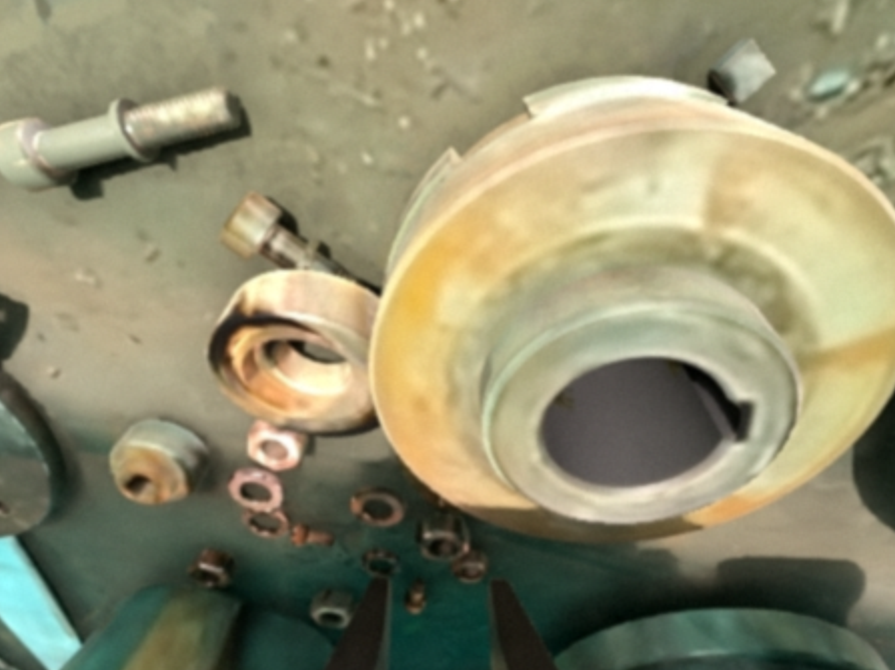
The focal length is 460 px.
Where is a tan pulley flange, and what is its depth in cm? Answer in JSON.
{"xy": [635, 293], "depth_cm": 4.2}
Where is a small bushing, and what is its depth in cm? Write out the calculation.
Position in the image: (157, 477)
Endpoints: (126, 432), (190, 495)
Apparent size = sqrt((190 - 126)^2 + (495 - 432)^2) = 90 px
Physical size ≈ 2.0 cm
Distance from the camera = focal length * physical size / apparent size = 460 * 2.0 / 90 = 10.2 cm
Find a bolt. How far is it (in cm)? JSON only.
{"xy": [253, 209], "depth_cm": 7.1}
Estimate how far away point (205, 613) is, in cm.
14.0
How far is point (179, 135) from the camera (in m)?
0.068
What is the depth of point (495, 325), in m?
0.050
